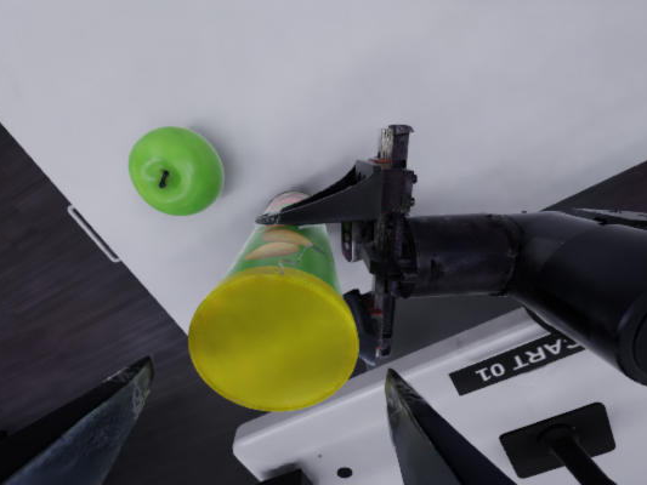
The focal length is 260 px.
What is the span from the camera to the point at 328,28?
24.4cm

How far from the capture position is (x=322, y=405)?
303mm

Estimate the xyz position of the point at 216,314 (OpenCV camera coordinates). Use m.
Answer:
(-0.043, 0.029, 0.102)

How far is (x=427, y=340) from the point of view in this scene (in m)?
0.49

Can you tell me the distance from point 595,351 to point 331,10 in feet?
0.99

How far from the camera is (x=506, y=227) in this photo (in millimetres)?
175

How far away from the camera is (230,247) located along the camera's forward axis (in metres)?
0.31

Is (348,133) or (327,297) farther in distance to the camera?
(348,133)

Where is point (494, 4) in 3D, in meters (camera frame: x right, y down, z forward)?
(0.149, -0.212, 0.249)

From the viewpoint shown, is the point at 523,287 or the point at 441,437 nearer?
the point at 441,437

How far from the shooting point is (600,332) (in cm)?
12.3

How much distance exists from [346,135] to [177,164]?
165 mm

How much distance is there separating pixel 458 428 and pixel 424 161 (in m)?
0.30

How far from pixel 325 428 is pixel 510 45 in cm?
43.2

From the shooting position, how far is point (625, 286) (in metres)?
0.12

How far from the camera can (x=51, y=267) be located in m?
0.98

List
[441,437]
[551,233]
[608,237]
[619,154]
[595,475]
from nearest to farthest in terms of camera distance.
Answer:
[441,437], [608,237], [551,233], [595,475], [619,154]
